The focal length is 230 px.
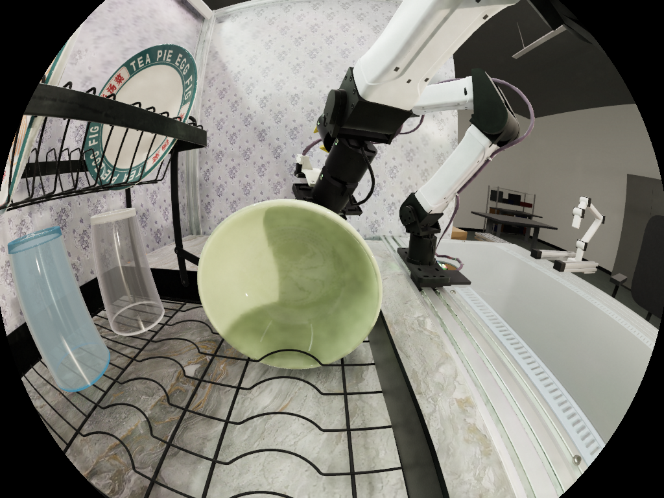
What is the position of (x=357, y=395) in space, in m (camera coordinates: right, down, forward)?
(0.024, 0.137, 0.186)

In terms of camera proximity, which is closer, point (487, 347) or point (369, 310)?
point (369, 310)

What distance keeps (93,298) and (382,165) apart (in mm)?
835

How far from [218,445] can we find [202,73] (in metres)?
1.076

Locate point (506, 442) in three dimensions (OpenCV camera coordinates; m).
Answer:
(0.157, 0.174, 0.113)

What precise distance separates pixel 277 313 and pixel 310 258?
0.238ft

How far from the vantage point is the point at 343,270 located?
9.02 inches

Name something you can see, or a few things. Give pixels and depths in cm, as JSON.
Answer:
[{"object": "black dish rack", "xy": [401, 403], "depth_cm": 12.0}, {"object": "light green bowl", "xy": [287, 296], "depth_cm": 24.2}, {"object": "light blue cup", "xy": [97, 353], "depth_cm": 12.3}, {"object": "clear cup", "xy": [114, 235], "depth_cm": 16.8}]

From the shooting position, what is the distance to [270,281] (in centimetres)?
23.7

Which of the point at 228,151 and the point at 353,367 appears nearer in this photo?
the point at 353,367

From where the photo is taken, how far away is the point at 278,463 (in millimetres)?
115

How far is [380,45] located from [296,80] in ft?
2.241

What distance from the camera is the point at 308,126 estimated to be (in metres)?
0.719

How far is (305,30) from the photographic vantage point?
1.950 feet

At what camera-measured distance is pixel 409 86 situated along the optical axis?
16.9 cm

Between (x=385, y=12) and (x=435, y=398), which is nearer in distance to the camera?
(x=435, y=398)

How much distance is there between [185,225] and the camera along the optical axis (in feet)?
2.577

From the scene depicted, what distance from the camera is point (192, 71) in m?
0.173
